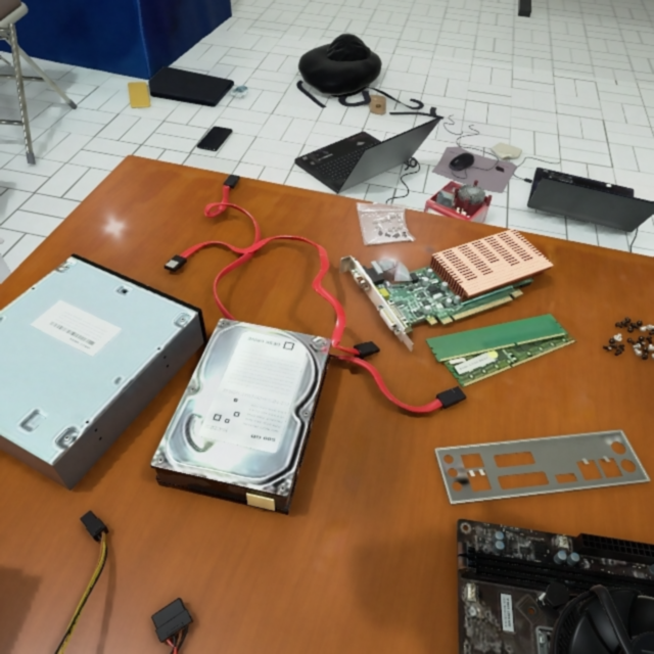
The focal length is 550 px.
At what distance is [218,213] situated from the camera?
61.7cm

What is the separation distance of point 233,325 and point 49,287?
0.169 metres

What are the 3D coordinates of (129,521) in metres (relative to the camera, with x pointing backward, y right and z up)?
(-0.390, -0.141, -0.139)

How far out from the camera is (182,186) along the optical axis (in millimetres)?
667

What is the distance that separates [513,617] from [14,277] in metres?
0.534

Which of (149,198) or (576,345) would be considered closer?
(576,345)

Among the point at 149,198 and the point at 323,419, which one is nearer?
the point at 323,419

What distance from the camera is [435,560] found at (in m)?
0.380

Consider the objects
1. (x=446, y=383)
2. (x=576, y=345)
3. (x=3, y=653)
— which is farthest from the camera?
(x=576, y=345)

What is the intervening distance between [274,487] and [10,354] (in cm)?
24.0

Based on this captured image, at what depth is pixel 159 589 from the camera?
1.184 feet

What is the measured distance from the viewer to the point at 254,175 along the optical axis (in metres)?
2.021

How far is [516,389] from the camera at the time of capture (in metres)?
0.481

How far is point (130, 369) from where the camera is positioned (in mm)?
428

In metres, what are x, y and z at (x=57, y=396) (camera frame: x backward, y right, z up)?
(-0.409, -0.202, -0.052)

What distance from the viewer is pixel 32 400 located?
40.6cm

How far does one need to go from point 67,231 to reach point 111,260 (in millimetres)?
75
